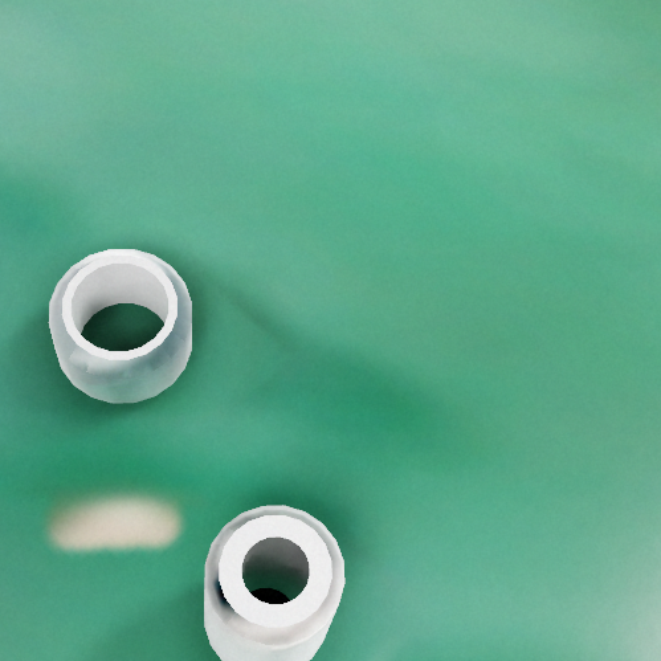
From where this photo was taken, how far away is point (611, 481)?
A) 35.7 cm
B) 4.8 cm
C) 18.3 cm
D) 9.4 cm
A)
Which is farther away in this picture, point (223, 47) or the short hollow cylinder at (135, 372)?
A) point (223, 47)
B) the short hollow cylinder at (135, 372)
A)
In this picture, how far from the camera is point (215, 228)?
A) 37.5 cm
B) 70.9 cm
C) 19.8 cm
A)
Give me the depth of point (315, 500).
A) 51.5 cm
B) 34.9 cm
B)
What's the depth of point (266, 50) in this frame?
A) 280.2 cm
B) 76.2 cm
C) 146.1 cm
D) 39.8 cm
D)
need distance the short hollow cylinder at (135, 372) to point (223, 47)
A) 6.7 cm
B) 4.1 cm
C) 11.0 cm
C)
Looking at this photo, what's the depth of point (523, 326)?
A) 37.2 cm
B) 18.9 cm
A)
